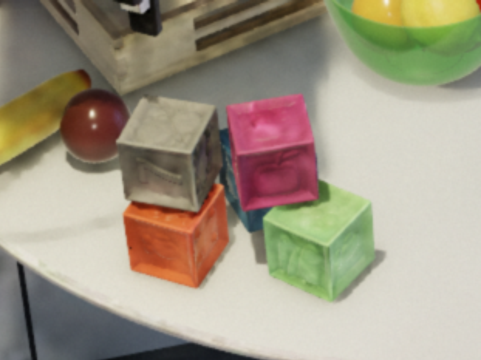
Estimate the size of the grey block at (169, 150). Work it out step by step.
Physical size ~ 7.4 cm
Opposite edges: (160, 207), (177, 100)
Size in the image = sqrt((177 - 160)**2 + (207 - 100)**2) = 108 px
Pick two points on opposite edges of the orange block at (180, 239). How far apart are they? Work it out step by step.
Physical size ~ 7.4 cm
Opposite edges: (127, 247), (228, 232)
Size in the image = sqrt((228 - 127)**2 + (247 - 232)**2) = 102 px
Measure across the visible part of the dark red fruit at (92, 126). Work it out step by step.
Physical size ~ 5.4 cm
Opposite edges: (80, 160), (106, 89)
Size in the image = sqrt((106 - 80)**2 + (160 - 89)**2) = 76 px
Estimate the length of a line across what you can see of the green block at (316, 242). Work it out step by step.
Physical size ~ 7.4 cm
Opposite edges: (298, 287), (340, 188)
Size in the image = sqrt((340 - 298)**2 + (287 - 188)**2) = 108 px
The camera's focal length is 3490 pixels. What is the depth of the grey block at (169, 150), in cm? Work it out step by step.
Depth = focal length * physical size / size in the image = 3490 * 7.4 / 108 = 239.1 cm
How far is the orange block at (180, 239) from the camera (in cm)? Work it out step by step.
Depth = focal length * physical size / size in the image = 3490 * 7.4 / 102 = 253.2 cm
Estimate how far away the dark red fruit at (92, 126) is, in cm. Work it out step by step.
Depth = focal length * physical size / size in the image = 3490 * 5.4 / 76 = 248.0 cm
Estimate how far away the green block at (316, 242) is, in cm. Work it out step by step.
Depth = focal length * physical size / size in the image = 3490 * 7.4 / 108 = 239.1 cm
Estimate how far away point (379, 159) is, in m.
2.498
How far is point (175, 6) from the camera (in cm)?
262.7
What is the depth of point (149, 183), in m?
2.381
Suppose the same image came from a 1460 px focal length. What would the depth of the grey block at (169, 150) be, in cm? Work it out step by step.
Depth = focal length * physical size / size in the image = 1460 * 7.4 / 108 = 100.0 cm
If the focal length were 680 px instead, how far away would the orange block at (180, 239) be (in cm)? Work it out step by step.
Depth = focal length * physical size / size in the image = 680 * 7.4 / 102 = 49.3 cm
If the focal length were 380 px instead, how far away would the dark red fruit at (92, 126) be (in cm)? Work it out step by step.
Depth = focal length * physical size / size in the image = 380 * 5.4 / 76 = 27.0 cm
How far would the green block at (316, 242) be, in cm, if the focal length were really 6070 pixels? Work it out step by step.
Depth = focal length * physical size / size in the image = 6070 * 7.4 / 108 = 415.9 cm
